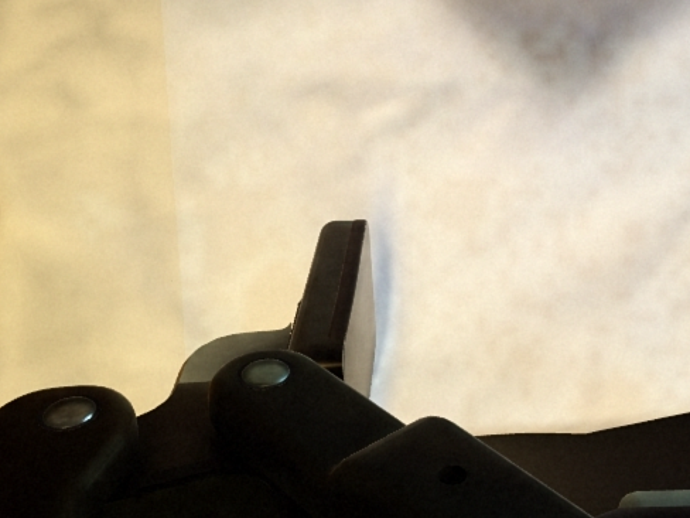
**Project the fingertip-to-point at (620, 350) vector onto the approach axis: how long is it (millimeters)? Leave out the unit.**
190

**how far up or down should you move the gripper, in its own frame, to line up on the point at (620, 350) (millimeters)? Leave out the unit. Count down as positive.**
+141

